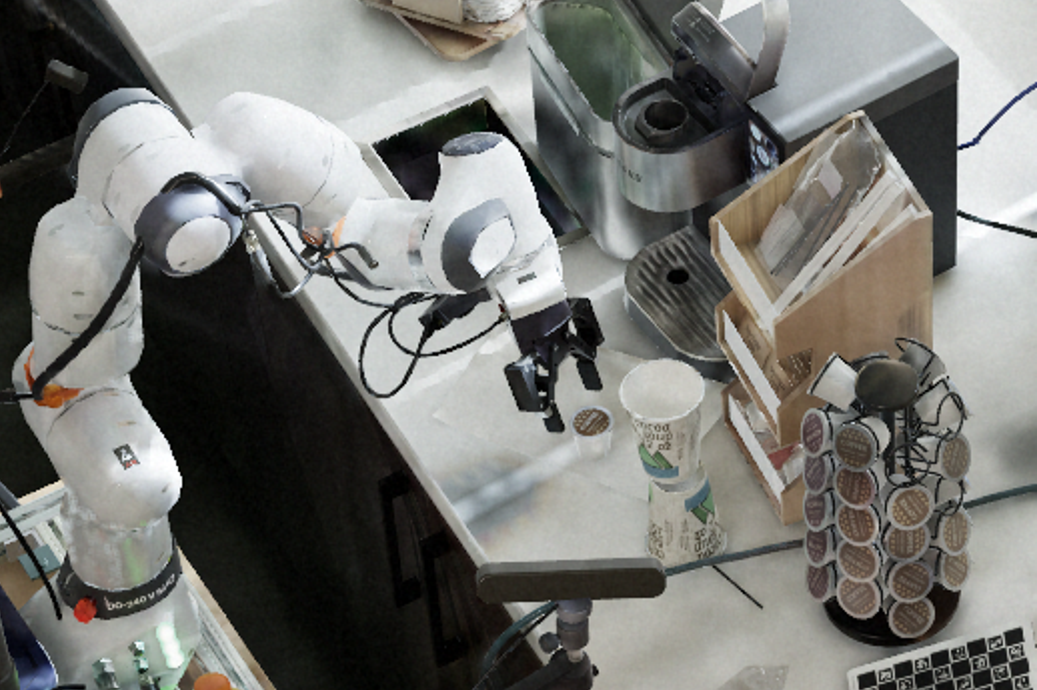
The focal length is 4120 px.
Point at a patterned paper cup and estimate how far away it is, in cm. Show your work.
Position in the image: (669, 457)
Endpoints: (661, 360), (661, 483)
Span in pixels = 483 − 360 = 123 px
Real span ≈ 13.2 cm
Distance = focal length × real span / span in pixels = 4120 × 13.2 / 123 = 442.1 cm
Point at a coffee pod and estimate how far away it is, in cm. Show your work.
Position in the image: (595, 421)
Endpoints: (591, 406), (591, 462)
Span in pixels = 462 − 406 = 56 px
Real span ≈ 6.1 cm
Distance = focal length × real span / span in pixels = 4120 × 6.1 / 56 = 448.8 cm
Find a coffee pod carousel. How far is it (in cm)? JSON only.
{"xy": [887, 383], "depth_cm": 410.5}
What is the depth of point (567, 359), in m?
4.631
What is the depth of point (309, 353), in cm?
489.1
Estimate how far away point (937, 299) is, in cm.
463.8
